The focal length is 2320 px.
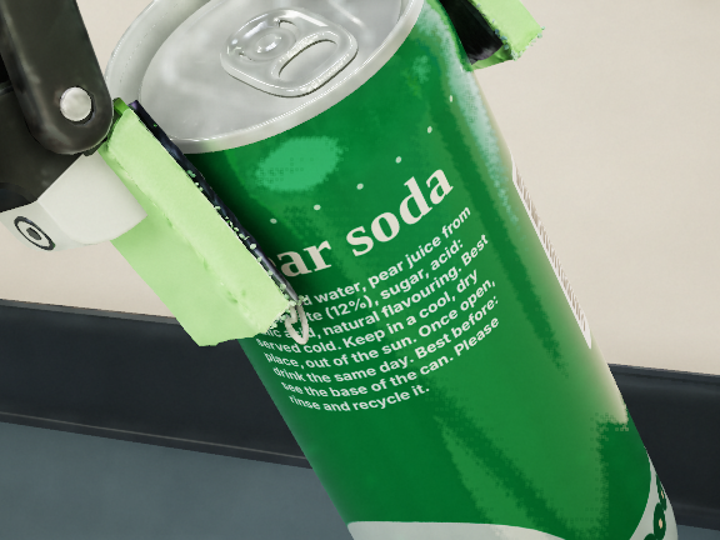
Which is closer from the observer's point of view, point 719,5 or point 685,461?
point 685,461

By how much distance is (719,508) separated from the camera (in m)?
0.476

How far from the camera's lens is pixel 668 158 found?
0.576 metres

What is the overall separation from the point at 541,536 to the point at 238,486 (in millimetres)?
174

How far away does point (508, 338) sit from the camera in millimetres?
357

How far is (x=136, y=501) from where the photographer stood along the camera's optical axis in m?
0.551

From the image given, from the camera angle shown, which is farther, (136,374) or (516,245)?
(136,374)

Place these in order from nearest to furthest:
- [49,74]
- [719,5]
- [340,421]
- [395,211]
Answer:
[49,74]
[395,211]
[340,421]
[719,5]

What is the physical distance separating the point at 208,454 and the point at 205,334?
0.699ft

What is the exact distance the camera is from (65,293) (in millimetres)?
633

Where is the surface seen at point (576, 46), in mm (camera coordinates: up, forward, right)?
(60, 627, 59)

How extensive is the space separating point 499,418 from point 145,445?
0.715ft

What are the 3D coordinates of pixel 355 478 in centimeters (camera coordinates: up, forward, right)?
(-3.3, 37.1, -0.1)

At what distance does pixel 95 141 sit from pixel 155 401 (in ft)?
0.833

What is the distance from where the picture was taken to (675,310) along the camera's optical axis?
53.3 cm

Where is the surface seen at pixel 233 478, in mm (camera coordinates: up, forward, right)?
(-49, 544, -30)

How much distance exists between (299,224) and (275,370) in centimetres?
3.5

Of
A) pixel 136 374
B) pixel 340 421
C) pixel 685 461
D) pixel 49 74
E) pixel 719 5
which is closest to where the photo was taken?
pixel 49 74

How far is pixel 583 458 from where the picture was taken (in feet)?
1.234

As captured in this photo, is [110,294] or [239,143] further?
[110,294]

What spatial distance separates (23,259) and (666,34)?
190 millimetres

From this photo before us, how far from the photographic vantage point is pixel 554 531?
1.239 ft

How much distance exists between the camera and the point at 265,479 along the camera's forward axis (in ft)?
1.769
